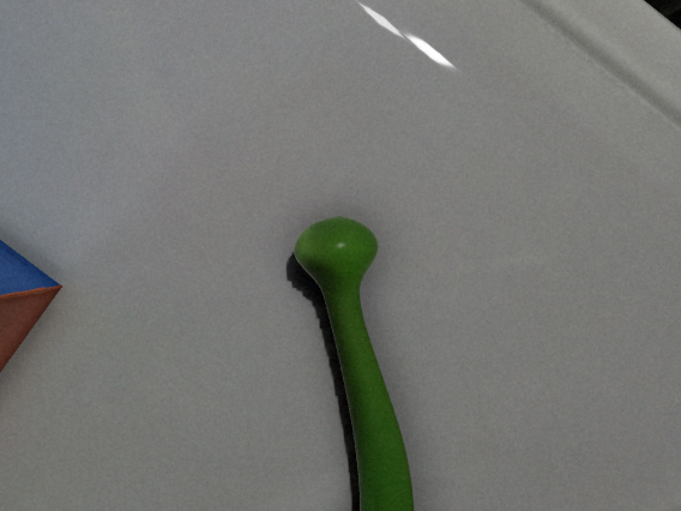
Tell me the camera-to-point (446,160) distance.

approximately 203 millimeters

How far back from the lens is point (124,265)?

approximately 204 millimeters

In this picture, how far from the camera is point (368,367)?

approximately 190 millimeters

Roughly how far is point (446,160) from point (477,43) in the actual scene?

approximately 31 millimeters

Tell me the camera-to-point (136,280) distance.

approximately 204 millimeters

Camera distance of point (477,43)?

approximately 205 millimeters

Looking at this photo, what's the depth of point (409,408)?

approximately 204 millimeters

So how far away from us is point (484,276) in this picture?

approximately 204 millimeters

